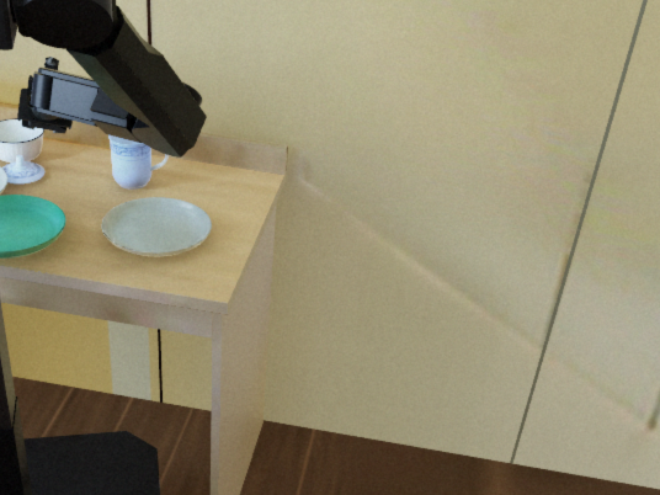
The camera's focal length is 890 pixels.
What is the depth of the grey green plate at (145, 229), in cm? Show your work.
Real span ≈ 20.0 cm
Edge pixels: (101, 226), (211, 226)
Span in pixels = 211 - 101 = 110 px
Distance from the camera = focal length · real span / span in pixels = 890 · 20.0 / 110 = 161.8 cm
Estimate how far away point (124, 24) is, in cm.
127.1
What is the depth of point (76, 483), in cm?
180.5
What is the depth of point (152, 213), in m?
1.71
